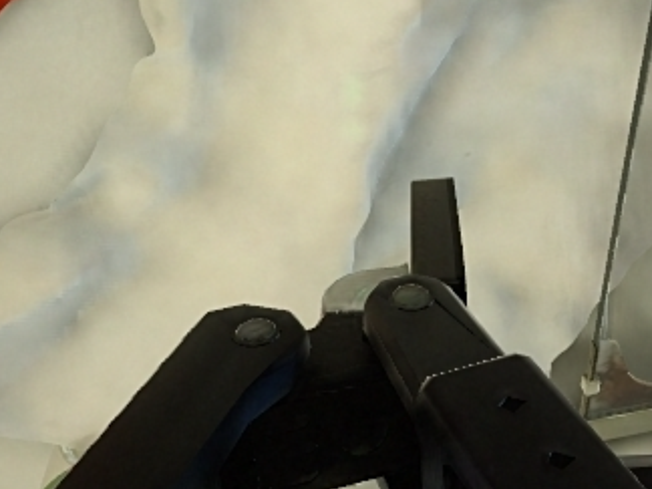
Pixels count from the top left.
Question: Would the spot at pixel (280, 170) be farther from the viewpoint than the spot at pixel (546, 403)?
Answer: yes

Question: camera to the spot at pixel (157, 407) distance pls
Answer in m. Tell me briefly.
Answer: Roughly 0.106 meters from the viewpoint.

Question: Give the depth of the spot at pixel (119, 145) relative to the camera. Answer in m. Tell me briefly.
Answer: 0.251 meters.

Question: Let me check the distance from the spot at pixel (280, 170) to the spot at pixel (119, 145). Answer in m. Tell me briefly.
Answer: Just about 0.039 meters.

Question: Let me know whether the spot at pixel (423, 109) is farther from the camera than 0.4 meters.
Answer: no

Question: how far away is the spot at pixel (500, 278) from the camera in this shot
Answer in m. Tell me briefly.
Answer: Estimated at 0.290 meters.

Question: How far is the spot at pixel (236, 61) from where the picture was taken (m)? Tell me briefly.
Answer: 0.240 meters from the camera.

Question: The spot at pixel (423, 109) to the spot at pixel (236, 61), how far (m)? Answer in a sentence.
Answer: The distance is about 0.051 meters.

